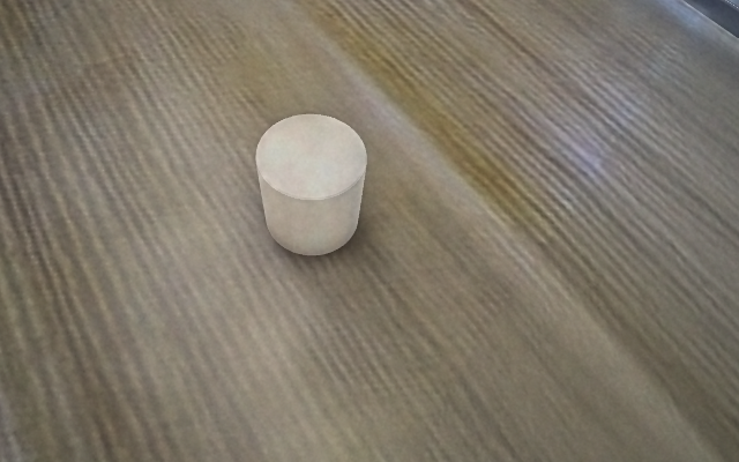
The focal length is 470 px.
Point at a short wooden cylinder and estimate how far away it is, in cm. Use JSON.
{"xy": [318, 153], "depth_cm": 12.2}
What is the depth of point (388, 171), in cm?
16.0
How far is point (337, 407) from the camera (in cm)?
12.0
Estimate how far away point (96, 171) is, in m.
0.148
